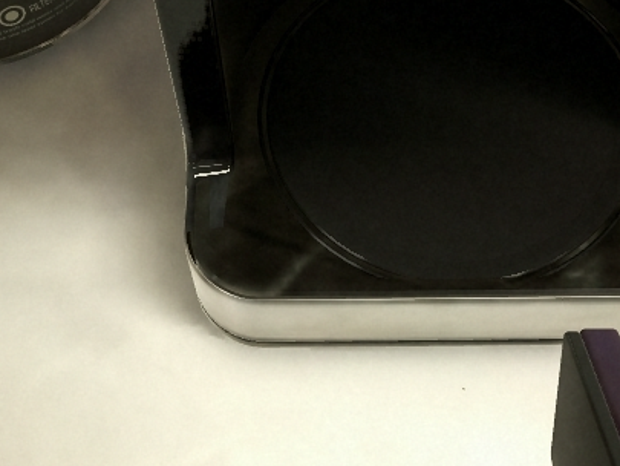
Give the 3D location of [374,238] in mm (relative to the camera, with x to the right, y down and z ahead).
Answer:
(23, 2, 397)

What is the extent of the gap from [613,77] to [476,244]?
0.301 ft

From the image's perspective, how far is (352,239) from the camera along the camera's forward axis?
39.7cm

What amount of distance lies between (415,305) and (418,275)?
11mm

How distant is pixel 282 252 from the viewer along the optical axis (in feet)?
1.30

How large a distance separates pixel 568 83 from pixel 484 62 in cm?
3.4

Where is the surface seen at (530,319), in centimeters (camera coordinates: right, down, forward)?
(8.1, 3.2, 40.0)

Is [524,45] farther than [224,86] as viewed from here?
Yes

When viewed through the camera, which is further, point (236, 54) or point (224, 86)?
point (236, 54)

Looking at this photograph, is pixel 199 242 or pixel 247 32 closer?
pixel 199 242

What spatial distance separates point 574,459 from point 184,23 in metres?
0.24

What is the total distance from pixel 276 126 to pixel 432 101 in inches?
2.41

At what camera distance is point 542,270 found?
391mm

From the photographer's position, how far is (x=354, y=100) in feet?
1.39

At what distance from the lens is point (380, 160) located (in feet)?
1.35

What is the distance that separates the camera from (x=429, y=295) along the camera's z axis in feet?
1.27

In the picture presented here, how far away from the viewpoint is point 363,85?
42.6 cm

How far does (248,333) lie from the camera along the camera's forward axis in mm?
414

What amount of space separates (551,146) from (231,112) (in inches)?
4.83

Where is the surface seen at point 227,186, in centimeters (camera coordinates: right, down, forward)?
(-3.1, -1.7, 40.8)

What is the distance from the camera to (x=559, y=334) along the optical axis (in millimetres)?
415
